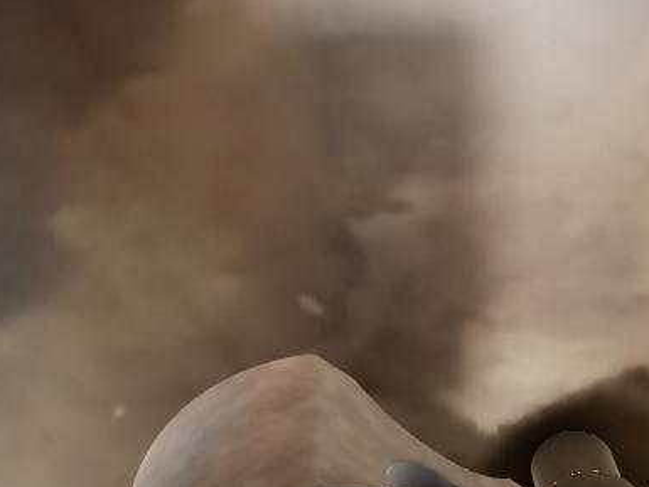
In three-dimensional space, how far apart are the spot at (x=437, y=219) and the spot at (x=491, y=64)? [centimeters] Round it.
3
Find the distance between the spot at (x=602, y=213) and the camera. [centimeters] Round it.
19
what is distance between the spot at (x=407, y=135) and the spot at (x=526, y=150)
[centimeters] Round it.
2
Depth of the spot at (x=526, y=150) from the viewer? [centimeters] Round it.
18
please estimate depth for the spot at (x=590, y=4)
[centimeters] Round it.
17
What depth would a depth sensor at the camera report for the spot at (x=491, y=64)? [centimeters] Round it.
18
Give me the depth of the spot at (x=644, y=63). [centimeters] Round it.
18
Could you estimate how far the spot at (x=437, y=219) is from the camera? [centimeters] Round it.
19
